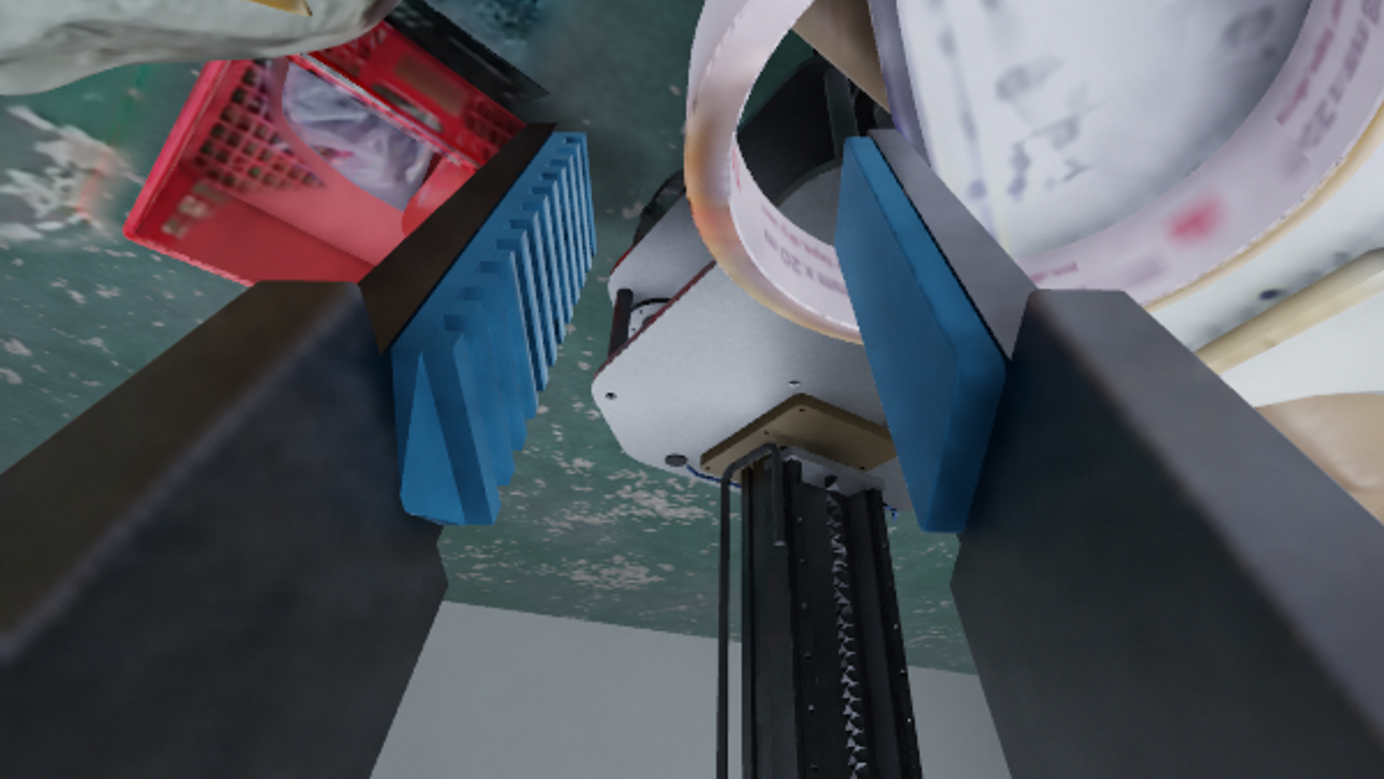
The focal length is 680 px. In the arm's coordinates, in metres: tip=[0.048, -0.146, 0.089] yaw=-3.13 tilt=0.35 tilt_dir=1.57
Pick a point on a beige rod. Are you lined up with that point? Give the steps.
Beige rod: pixel (1230, 352)
Spot straight below the gripper: (715, 115)
Offset right in the image: about 0.110 m
Offset up in the image: about -0.057 m
Image right, in the arm's axes = (cos(yaw), sin(yaw)) = (cos(-3.13), sin(-3.13)) = (-1.000, -0.012)
Image up, in the arm's axes = (-sin(yaw), cos(yaw)) = (0.012, -1.000)
Move = offset right * image right + offset up * image up = 0.110 * (-1.000, -0.012) + (-0.057) * (0.012, -1.000) = (-0.111, 0.056) m
Goal = tip + move = (0.048, -0.146) + (-0.111, 0.056) = (-0.063, -0.090) m
Distance to move = sqrt((-0.111)^2 + 0.056^2) = 0.124 m
Lined up (within 0.02 m)? 0.124 >= 0.02, so no
